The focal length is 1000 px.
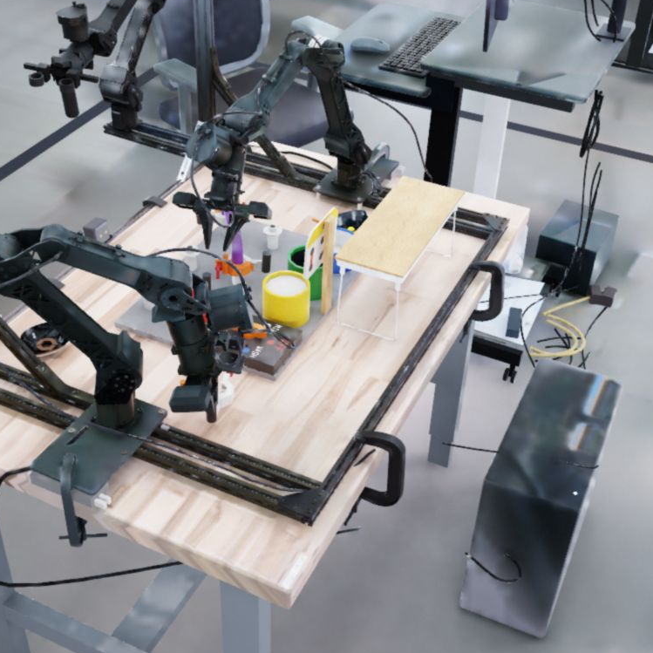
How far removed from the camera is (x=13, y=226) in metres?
3.669

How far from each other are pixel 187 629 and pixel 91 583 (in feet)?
0.894

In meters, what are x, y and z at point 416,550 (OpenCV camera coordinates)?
(0.229, 0.571, 2.541)

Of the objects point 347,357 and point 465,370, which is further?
point 465,370

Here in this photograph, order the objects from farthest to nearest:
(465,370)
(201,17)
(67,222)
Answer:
(67,222), (465,370), (201,17)

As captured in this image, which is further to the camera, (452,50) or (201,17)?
(452,50)

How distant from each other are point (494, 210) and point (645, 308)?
1337mm

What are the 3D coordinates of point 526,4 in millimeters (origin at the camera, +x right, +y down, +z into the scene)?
(596, -959, 2976)

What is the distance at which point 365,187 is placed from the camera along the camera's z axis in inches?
91.07

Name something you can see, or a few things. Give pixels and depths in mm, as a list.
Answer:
- small raised stand (343,267): 1855 mm
- computer (542,427): 2263 mm
- small folding table (402,222): 1939 mm

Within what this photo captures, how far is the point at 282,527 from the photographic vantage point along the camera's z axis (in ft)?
5.015

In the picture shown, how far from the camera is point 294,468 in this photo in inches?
64.07

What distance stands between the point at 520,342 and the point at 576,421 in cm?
79.9

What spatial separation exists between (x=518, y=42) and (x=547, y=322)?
0.960 m

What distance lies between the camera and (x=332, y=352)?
73.55 inches

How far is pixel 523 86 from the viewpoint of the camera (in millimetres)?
2513

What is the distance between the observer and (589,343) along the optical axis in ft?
10.653

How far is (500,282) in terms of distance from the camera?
2.068m
